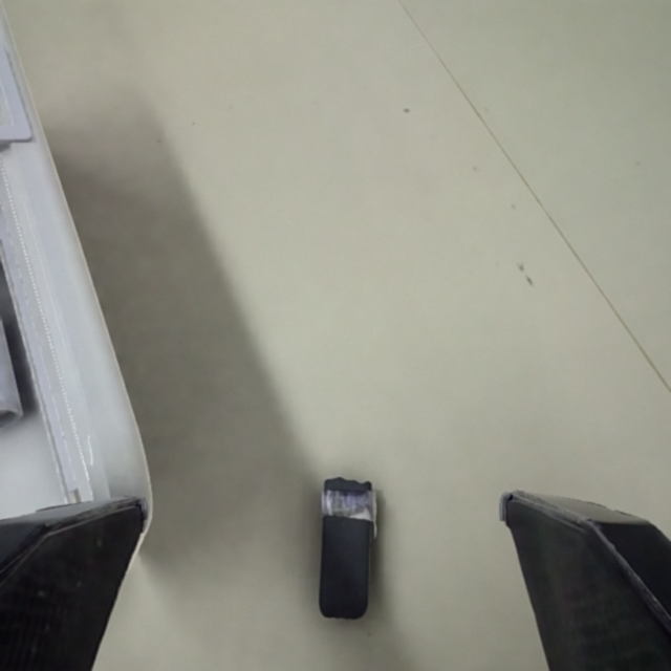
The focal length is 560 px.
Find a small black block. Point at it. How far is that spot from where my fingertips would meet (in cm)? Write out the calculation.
Where the fingertips would meet: pixel (323, 508), depth ≈ 9.0 cm
Small black block: pixel (339, 526), depth ≈ 17.2 cm
Forward = object depth − fingertip depth = 17.2 − 9.0 = 8.2 cm
Right of the fingertips ≈ 0.3 cm
Down from the fingertips ≈ 3.1 cm
Straight-line distance = √(forward² + right² + down²) = √(8.2² + 0.3² + 3.1²) = 8.8 cm
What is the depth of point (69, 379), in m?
0.10
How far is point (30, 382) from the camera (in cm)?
20.7
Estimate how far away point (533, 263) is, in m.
0.22
